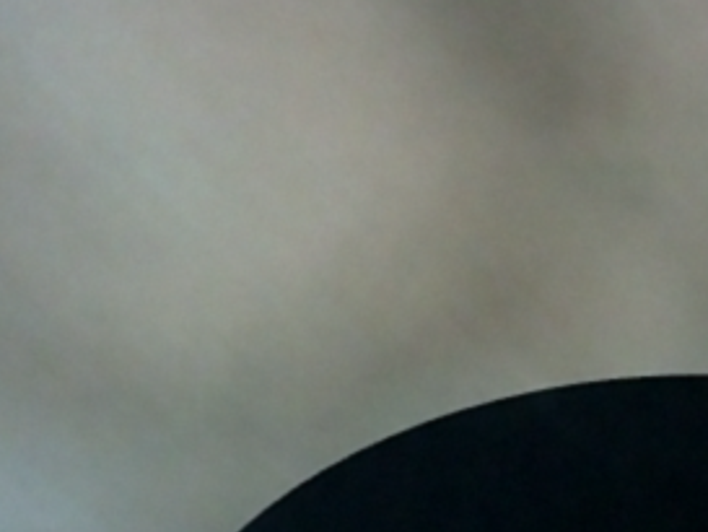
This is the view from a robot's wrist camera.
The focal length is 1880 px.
From where the picture was taken, the point at (411, 362) is about 0.17 metres away.
The distance between the lens and the point at (584, 450) is 0.09 metres.
The camera sees the point at (592, 73) at a depth of 0.15 metres.
Looking at the point at (584, 496) and the point at (190, 6), the one further back is the point at (190, 6).
Seen from the camera, the point at (125, 266) lies at a depth of 0.16 metres.
